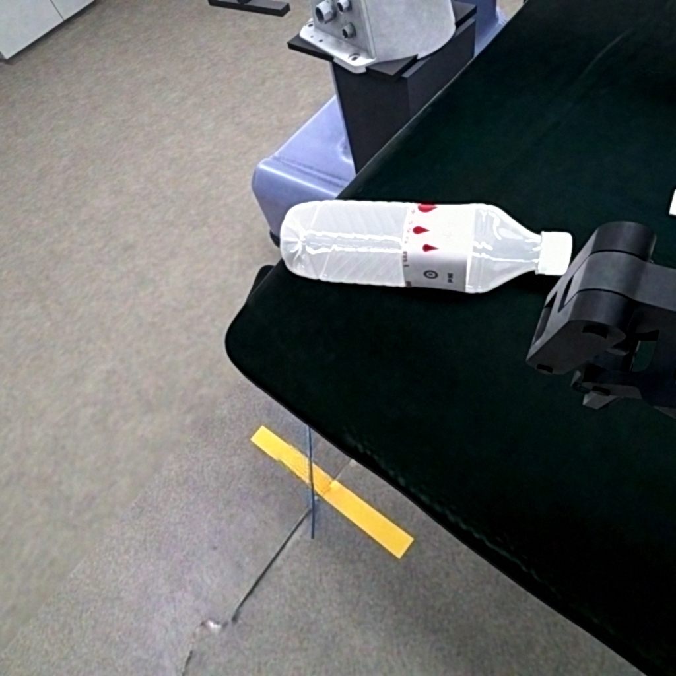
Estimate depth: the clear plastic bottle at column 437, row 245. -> 334 millimetres
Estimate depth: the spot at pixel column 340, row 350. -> 371 millimetres
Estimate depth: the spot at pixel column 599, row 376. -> 139 millimetres
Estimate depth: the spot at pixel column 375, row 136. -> 682 millimetres
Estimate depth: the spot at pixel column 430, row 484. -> 303 millimetres
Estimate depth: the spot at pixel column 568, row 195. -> 404 millimetres
